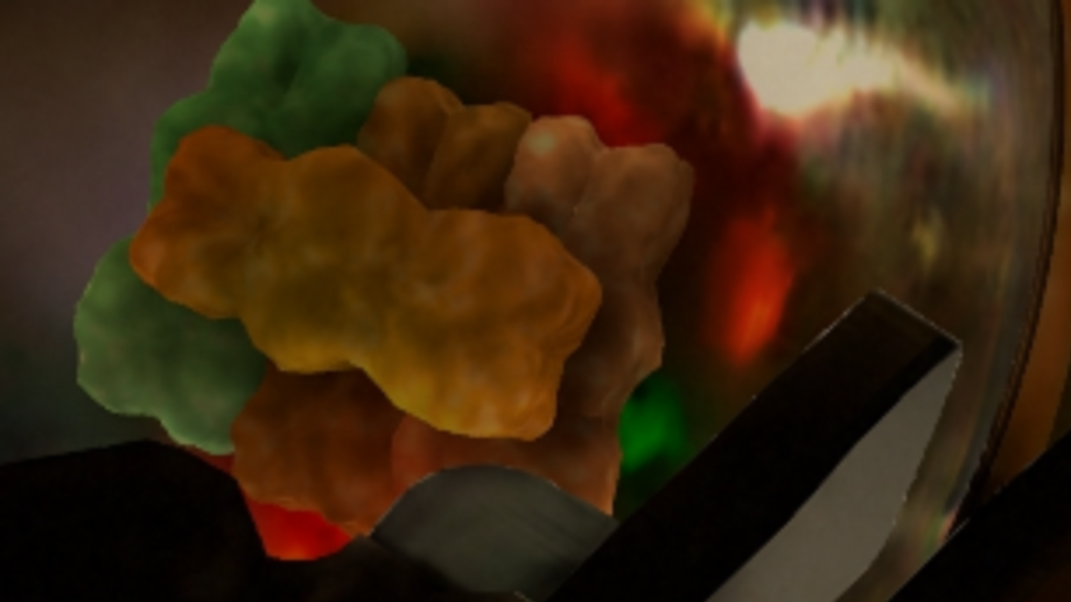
Measure the width of the yellow-orange gummy sweet @ 481,341 from the image. In mm, please.
It measures about 14 millimeters.

What's the distance to the yellow-orange gummy sweet @ 481,341 from the camera position, in mm?
It's roughly 602 millimeters from the lens.

What would the yellow-orange gummy sweet @ 481,341 measure tip to tip, in mm?
30 millimeters or so.

